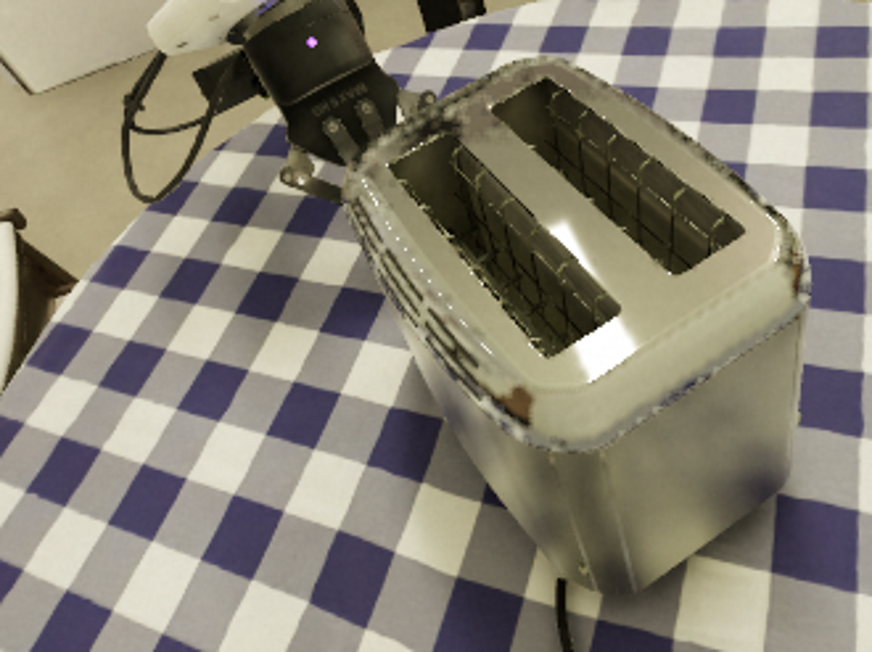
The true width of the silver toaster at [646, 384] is 17 cm.
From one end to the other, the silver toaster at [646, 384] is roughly 25 cm.
